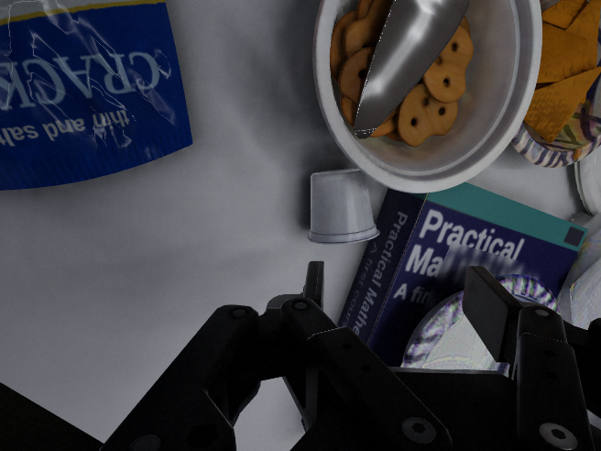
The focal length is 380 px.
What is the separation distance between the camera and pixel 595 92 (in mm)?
317

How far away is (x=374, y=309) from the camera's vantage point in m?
0.277

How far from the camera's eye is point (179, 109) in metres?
0.222

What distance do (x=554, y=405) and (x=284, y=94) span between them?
0.223 metres

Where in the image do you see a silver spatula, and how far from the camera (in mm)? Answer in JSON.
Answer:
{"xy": [438, 2], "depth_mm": 219}

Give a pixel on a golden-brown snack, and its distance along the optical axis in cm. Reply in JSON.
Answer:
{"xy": [450, 65], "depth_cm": 24.7}

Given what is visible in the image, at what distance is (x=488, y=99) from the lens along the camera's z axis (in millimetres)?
256

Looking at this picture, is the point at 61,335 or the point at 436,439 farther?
the point at 61,335

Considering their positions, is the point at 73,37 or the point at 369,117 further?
the point at 369,117

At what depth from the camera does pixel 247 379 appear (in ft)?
0.379

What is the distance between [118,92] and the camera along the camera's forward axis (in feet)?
0.653

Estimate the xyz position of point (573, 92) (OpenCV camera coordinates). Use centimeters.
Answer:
(21.2, -10.3, 28.3)

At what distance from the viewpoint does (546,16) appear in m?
0.261

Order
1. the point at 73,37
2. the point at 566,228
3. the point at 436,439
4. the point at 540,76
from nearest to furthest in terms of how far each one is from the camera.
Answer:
the point at 436,439
the point at 73,37
the point at 540,76
the point at 566,228

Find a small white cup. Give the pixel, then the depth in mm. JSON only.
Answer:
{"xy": [332, 222], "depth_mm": 245}

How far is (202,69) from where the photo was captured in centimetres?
23.1

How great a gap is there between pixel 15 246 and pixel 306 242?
0.179 metres

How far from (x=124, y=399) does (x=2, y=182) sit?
16.8 centimetres

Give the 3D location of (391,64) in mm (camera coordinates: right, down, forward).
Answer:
(56, -99, 231)

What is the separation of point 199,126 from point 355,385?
201 millimetres

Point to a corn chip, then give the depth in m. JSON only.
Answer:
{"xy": [549, 119], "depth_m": 0.295}
